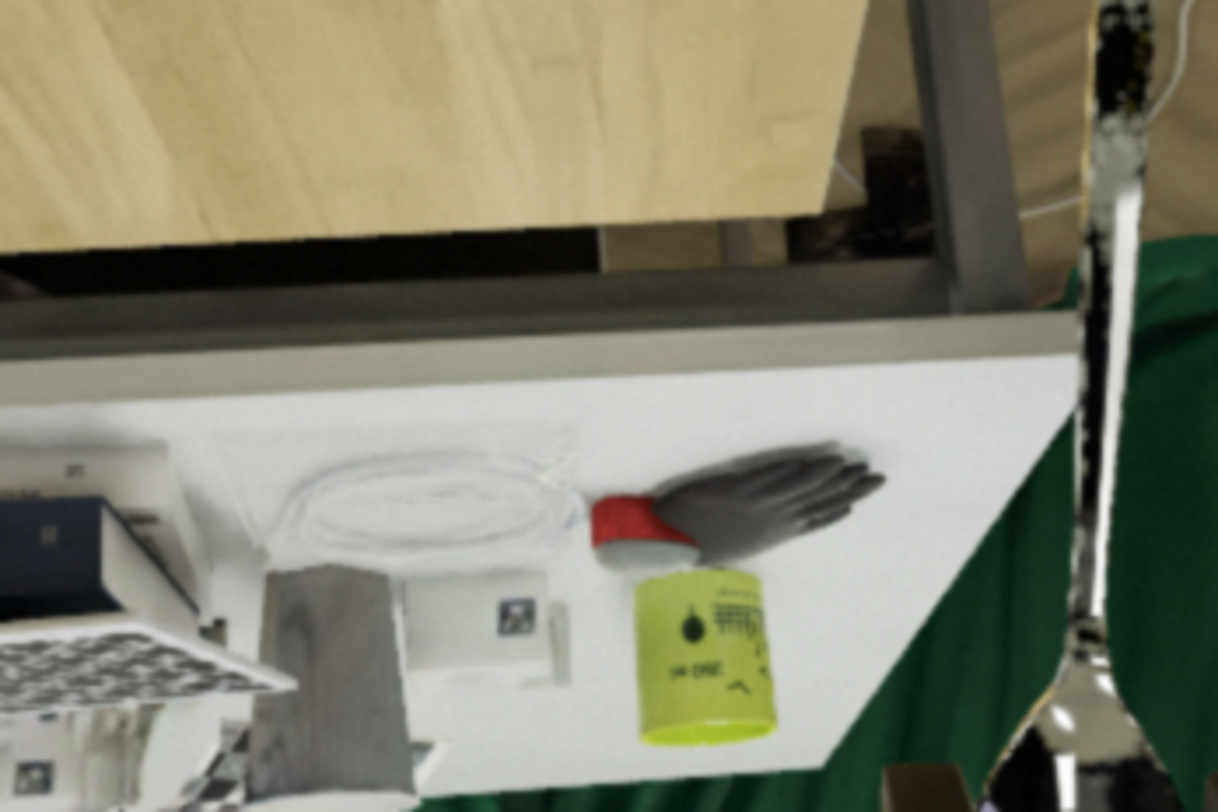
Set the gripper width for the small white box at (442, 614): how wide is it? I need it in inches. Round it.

approx. 3 inches

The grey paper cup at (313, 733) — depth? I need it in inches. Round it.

approx. 38 inches

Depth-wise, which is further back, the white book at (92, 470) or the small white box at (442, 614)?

the small white box

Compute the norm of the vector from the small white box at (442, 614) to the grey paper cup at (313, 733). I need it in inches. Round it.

approx. 5 inches

